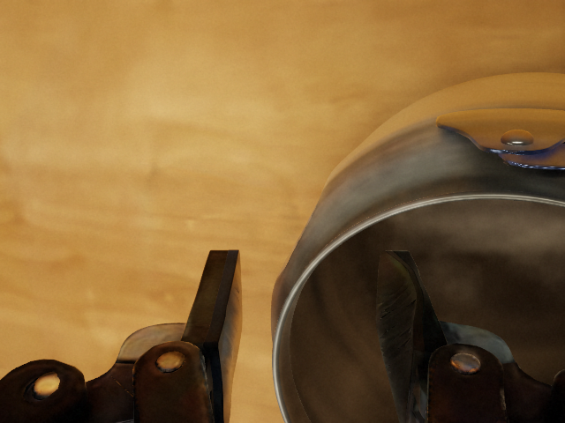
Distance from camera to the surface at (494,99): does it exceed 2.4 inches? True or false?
true
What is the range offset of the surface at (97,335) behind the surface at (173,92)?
approximately 2.5 inches
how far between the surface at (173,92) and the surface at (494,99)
approximately 4.5 inches
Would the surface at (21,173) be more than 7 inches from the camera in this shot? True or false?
true
